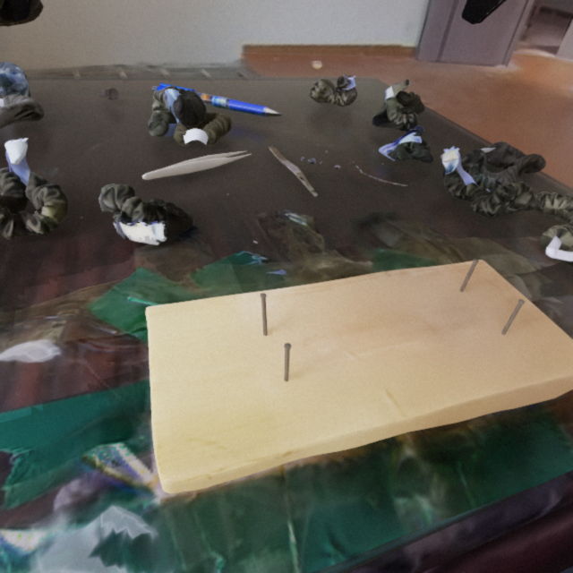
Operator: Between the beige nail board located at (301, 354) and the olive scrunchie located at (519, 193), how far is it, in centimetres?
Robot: I get 23.0 cm.
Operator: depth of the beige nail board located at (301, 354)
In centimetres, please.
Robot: Roughly 16.6 cm from the viewpoint.
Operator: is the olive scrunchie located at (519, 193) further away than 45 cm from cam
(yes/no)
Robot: No.
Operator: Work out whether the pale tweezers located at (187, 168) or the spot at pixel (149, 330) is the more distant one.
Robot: The pale tweezers located at (187, 168) lies farther out.
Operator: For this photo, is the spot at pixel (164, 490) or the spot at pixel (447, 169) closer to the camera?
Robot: That would be the spot at pixel (164, 490).
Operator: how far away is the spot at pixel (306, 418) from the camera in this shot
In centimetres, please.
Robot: 14.4 cm from the camera.
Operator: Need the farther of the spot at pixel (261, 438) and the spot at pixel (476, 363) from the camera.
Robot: The spot at pixel (476, 363) is further.
